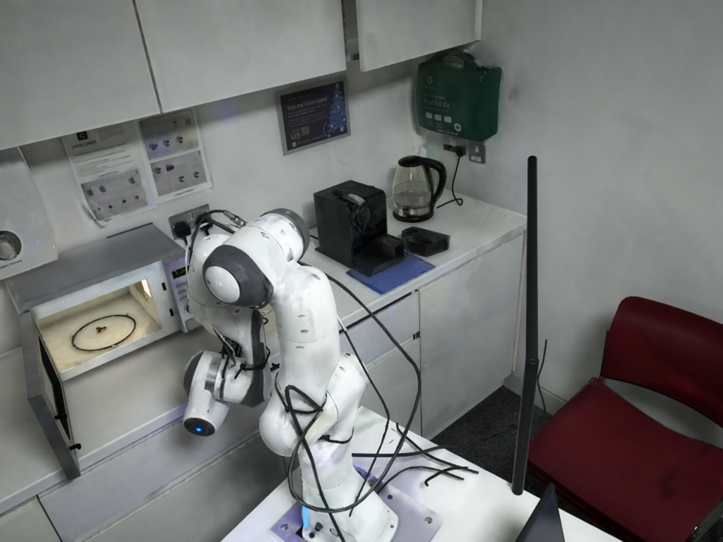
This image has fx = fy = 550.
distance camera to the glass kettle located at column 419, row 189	214 cm.
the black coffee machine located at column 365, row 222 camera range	183 cm.
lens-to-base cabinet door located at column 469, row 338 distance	219 cm.
